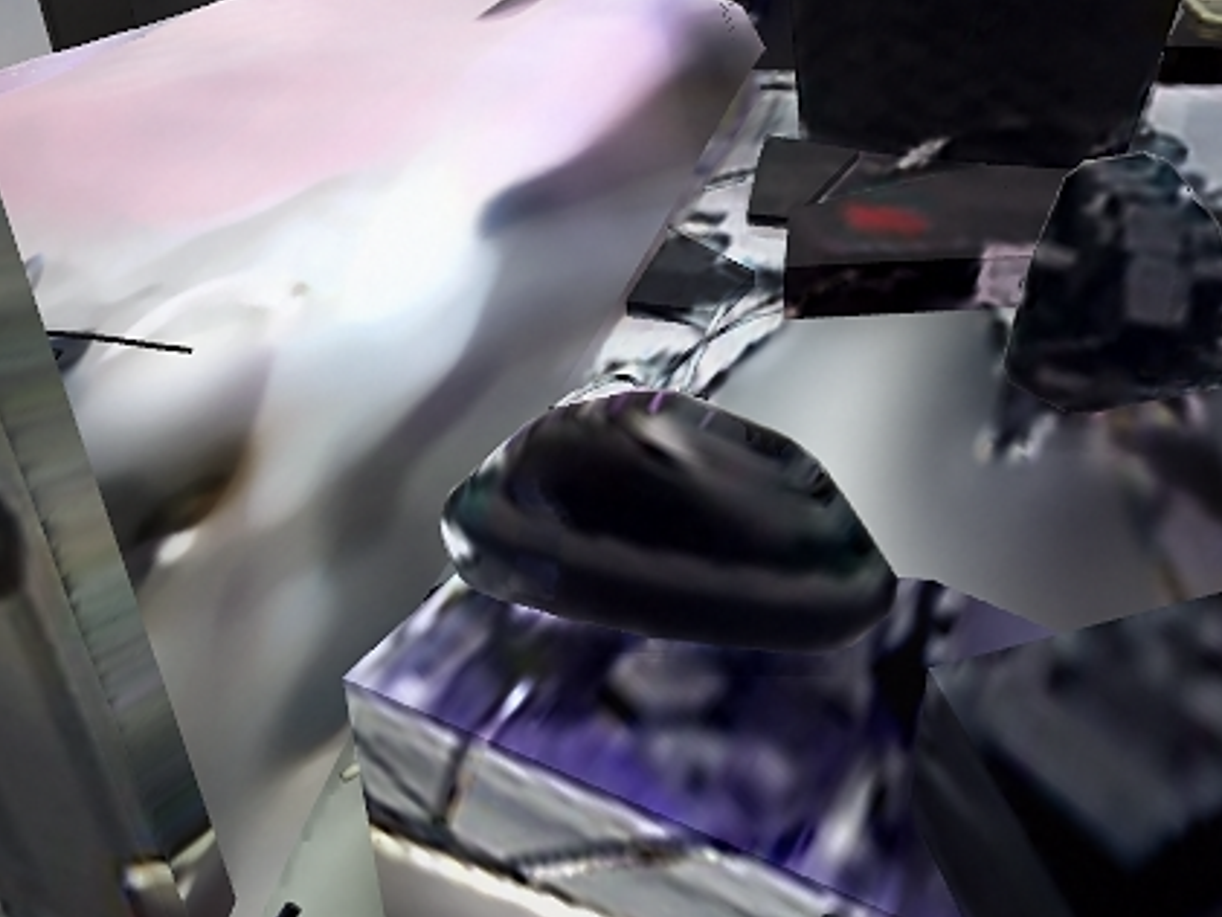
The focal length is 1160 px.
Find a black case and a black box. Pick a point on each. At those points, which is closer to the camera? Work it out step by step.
Black case: at (753, 535), depth: about 30.4 cm
Black box: at (1211, 770), depth: about 25.4 cm
Depths: 25.4 < 30.4
Closer: black box
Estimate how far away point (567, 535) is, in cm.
31.7
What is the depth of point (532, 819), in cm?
33.0
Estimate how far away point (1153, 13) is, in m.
1.026
